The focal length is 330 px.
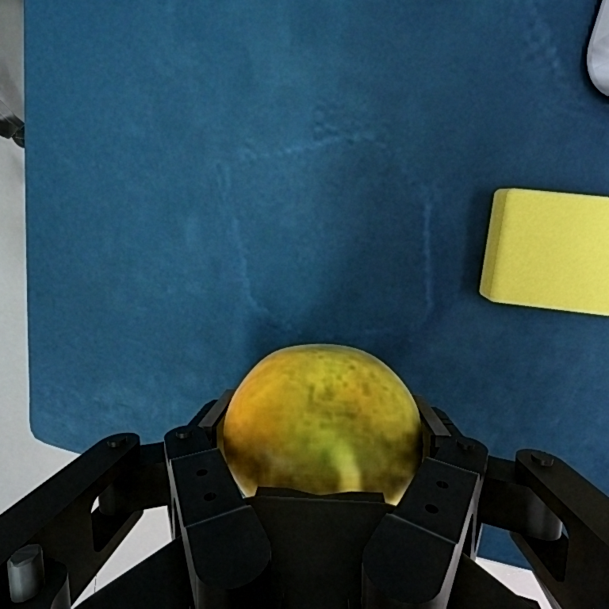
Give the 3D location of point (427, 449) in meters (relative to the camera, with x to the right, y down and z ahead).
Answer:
(0.041, 0.048, 0.110)

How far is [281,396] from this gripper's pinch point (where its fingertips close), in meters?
0.046

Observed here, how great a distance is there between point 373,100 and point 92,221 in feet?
0.565

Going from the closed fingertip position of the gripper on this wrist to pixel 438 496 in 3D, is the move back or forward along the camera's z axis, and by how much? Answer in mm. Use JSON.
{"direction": "back", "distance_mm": 78}

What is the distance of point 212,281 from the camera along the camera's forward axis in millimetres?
203

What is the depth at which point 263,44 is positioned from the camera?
16.3 cm

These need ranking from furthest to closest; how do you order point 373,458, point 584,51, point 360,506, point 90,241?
point 90,241 → point 584,51 → point 373,458 → point 360,506

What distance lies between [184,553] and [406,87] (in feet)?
0.656

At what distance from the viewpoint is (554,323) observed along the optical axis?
0.647ft

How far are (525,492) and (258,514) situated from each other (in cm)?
7.1

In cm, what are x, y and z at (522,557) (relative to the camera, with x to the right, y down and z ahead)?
(16.9, 19.6, 25.6)

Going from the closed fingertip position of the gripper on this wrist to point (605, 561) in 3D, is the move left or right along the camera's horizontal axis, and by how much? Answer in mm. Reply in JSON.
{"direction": "right", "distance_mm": 50}

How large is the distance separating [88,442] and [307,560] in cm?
25.4

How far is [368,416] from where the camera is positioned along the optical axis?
0.108 meters

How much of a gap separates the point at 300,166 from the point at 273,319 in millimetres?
91

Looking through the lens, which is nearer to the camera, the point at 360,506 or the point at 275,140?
the point at 360,506

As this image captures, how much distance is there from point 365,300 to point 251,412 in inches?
4.55

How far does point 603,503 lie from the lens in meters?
0.075

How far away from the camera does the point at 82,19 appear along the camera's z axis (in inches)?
6.48

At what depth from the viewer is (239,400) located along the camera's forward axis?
0.111 metres

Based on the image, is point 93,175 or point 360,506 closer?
point 360,506

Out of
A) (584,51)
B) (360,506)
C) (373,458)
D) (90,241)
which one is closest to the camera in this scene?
(360,506)

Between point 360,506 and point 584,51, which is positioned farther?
point 584,51

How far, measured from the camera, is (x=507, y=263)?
17.1cm

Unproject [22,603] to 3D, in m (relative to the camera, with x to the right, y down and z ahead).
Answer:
(-0.051, 0.054, 0.059)

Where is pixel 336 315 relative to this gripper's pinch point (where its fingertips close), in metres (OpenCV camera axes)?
(0.012, -0.041, 0.057)

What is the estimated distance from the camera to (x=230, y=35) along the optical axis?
6.41 inches
